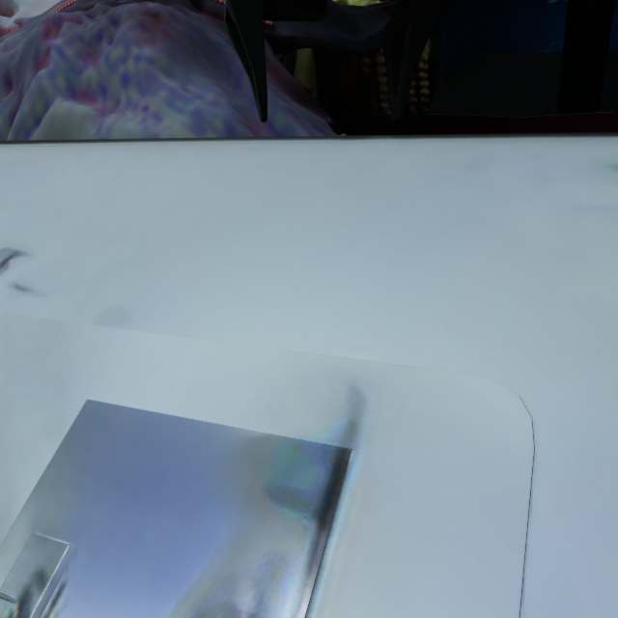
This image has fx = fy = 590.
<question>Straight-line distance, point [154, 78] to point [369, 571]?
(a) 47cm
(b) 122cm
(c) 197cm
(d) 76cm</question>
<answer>a</answer>
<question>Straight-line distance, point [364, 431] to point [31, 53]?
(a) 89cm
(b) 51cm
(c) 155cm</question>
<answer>b</answer>
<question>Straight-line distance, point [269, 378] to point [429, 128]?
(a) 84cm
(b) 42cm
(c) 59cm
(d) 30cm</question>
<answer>c</answer>
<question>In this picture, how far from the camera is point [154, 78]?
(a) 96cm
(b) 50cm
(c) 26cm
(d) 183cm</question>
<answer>b</answer>
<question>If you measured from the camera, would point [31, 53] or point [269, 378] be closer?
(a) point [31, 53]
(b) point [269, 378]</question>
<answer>b</answer>
